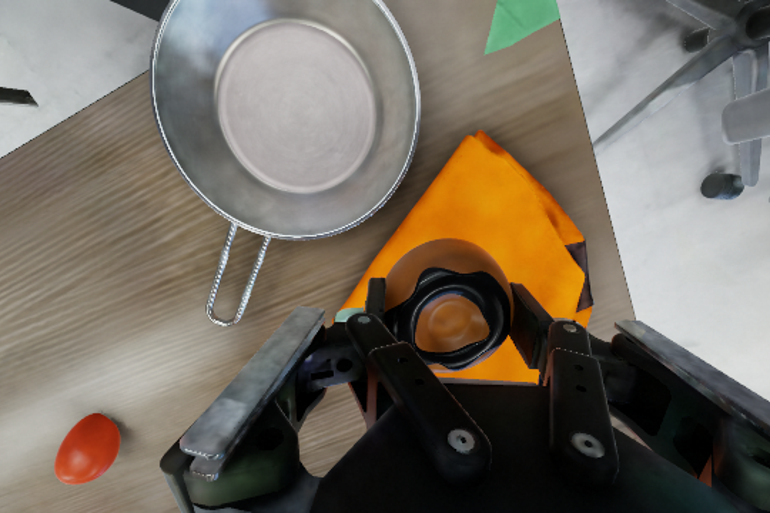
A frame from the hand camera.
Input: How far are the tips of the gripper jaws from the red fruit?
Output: I'd put it at 28.7cm.
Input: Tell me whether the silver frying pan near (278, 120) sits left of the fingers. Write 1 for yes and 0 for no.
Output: 1
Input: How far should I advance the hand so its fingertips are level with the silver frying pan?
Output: About 5.9cm, forward only.
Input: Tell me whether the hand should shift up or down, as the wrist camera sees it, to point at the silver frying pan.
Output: The answer is up.
